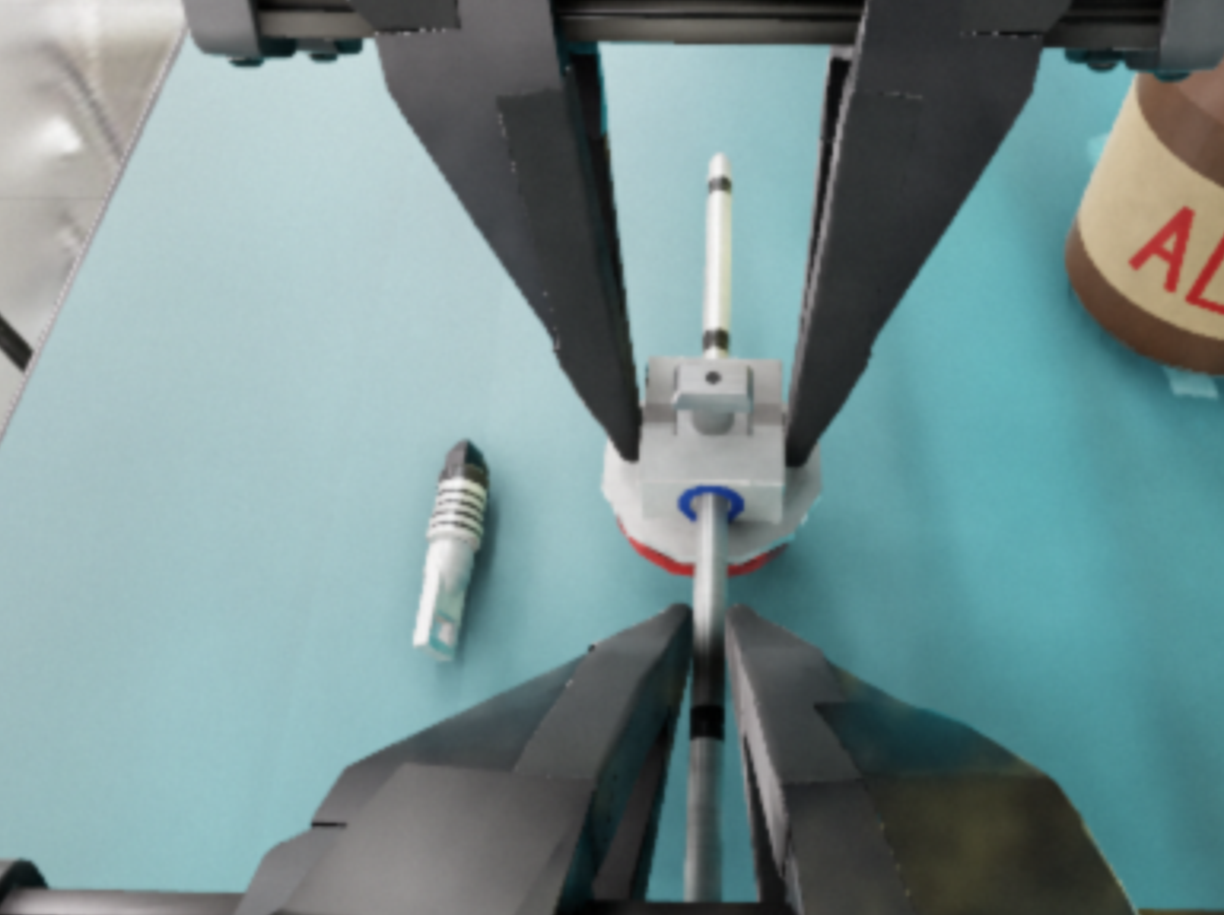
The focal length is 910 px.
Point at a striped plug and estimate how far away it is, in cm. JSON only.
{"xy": [453, 560], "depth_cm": 20.3}
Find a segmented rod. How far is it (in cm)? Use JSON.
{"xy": [701, 751], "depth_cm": 15.1}
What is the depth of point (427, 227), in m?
0.271
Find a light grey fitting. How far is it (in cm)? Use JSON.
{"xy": [726, 411], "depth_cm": 17.2}
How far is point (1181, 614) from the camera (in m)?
0.211
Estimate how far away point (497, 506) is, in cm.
22.3
